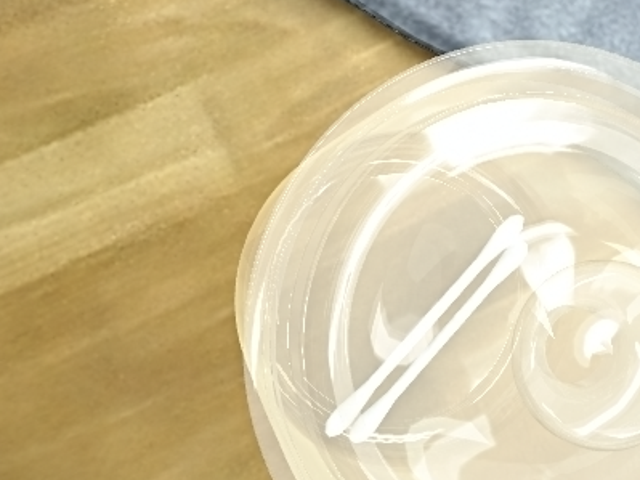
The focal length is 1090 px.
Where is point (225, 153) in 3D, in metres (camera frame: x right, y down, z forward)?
(-0.023, -0.021, 0.260)

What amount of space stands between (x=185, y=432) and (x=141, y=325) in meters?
0.027

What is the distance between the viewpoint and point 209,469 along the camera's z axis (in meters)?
0.261

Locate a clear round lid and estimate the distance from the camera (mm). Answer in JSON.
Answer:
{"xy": [637, 384], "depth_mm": 144}

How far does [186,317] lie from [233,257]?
0.058 ft

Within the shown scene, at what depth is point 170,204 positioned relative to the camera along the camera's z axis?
0.258m

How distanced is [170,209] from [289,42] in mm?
49

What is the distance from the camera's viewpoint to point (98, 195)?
25.6 centimetres

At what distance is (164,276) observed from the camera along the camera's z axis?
0.258 meters

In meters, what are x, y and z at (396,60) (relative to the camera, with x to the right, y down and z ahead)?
(0.019, -0.044, 0.267)

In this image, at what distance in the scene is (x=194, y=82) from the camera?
259 millimetres

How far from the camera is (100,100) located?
25.5 centimetres

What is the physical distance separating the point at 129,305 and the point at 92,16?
68mm

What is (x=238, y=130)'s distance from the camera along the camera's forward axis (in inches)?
10.26

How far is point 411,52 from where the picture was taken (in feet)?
0.876
